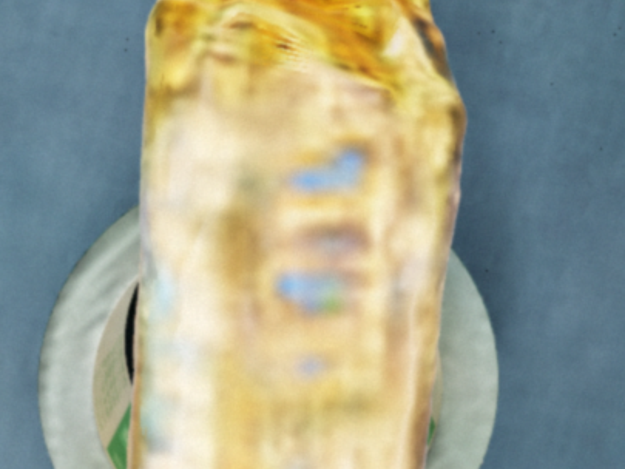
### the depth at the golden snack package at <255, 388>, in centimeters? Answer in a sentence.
The range from the camera to the golden snack package at <255, 388> is 17.9 centimetres.

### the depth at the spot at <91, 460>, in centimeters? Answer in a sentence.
The range from the camera to the spot at <91, 460> is 23.0 centimetres.

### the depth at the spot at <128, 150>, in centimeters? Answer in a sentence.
The range from the camera to the spot at <128, 150> is 26.5 centimetres.

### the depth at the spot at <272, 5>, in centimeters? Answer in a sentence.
The range from the camera to the spot at <272, 5> is 18.6 centimetres.

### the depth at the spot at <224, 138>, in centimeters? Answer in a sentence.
The range from the camera to the spot at <224, 138> is 17.3 centimetres.

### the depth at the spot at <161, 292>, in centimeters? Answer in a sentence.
The range from the camera to the spot at <161, 292> is 17.7 centimetres.

